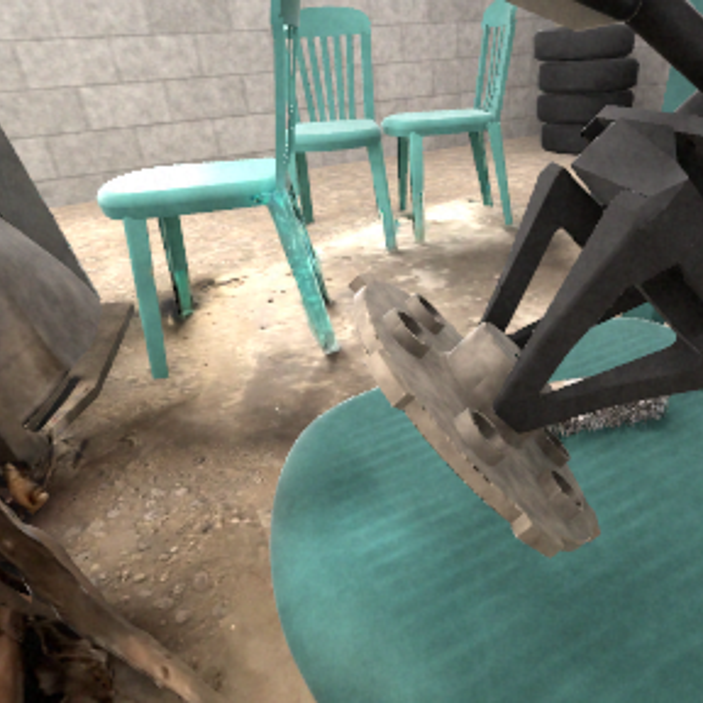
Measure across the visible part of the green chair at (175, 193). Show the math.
Physical size ≈ 39.4 cm
Edge pixels: (98, 202), (292, 181)
Apparent size = √((292 - 98)² + (202 - 181)²) = 195 px
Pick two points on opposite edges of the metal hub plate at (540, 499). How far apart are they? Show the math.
Physical size ≈ 12.7 cm
Edge pixels: (360, 273), (600, 533)
Apparent size = √((600 - 360)² + (533 - 273)²) = 354 px
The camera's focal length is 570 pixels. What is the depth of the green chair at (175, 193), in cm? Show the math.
Depth = focal length × physical size / apparent size = 570 × 39.4 / 195 = 115.2 cm
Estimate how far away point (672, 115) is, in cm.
16.9
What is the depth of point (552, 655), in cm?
24.6
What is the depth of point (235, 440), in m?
1.063
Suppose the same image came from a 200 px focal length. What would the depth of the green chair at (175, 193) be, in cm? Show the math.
Depth = focal length × physical size / apparent size = 200 × 39.4 / 195 = 40.4 cm
